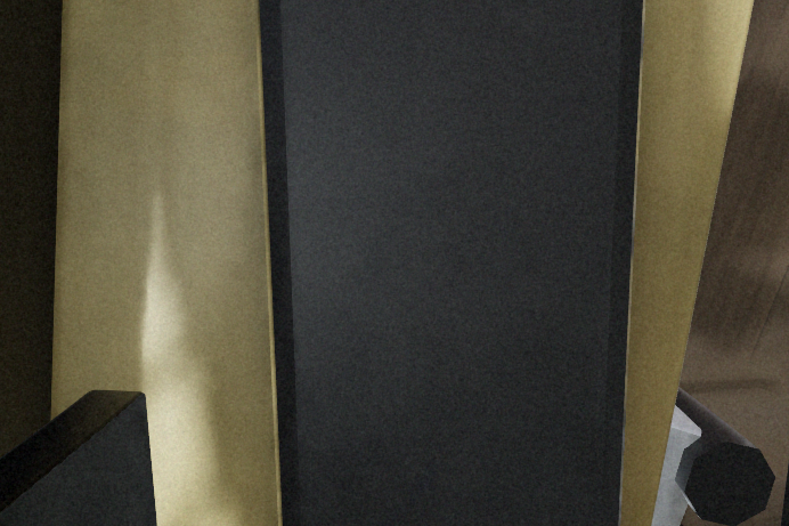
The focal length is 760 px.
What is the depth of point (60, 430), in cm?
7.8
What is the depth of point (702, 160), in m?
0.160
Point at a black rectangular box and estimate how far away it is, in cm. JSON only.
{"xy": [414, 302], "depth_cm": 13.1}
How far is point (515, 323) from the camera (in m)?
0.132
